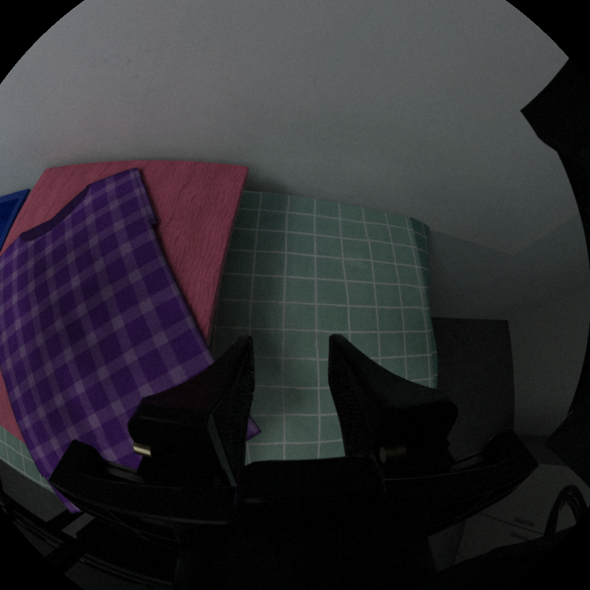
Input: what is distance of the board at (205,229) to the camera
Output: Roughly 10.8 inches.
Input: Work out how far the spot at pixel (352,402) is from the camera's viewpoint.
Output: It's about 3.2 inches away.
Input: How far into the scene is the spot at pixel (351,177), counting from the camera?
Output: Its depth is about 15.0 inches.
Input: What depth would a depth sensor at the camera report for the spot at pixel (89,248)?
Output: Approximately 9.2 inches.
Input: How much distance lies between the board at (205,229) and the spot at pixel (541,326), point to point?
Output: Best guess: 77.2 inches.
